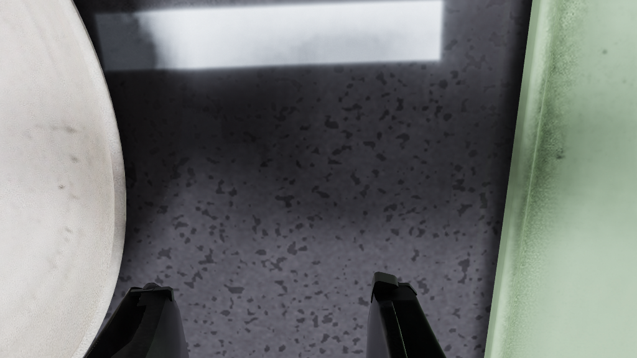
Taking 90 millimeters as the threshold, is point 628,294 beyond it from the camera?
Yep
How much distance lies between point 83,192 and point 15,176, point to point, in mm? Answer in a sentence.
The actual distance between point 83,192 and point 15,176 is close to 21 millimeters.
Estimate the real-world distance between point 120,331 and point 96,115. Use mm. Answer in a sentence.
The direct distance between point 120,331 and point 96,115 works out to 65 millimeters.
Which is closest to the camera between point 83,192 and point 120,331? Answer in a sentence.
Of point 120,331 and point 83,192, the one nearer the lens is point 120,331.
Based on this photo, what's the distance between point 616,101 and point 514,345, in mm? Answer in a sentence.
Point 616,101 and point 514,345 sit about 78 millimeters from each other.
